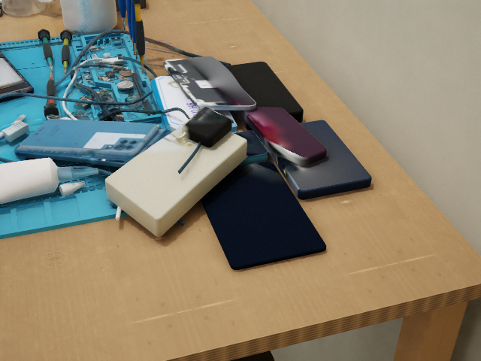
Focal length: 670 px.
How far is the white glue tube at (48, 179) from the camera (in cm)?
68.9
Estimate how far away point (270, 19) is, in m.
1.082
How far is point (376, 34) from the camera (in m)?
0.760
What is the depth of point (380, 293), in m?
0.596
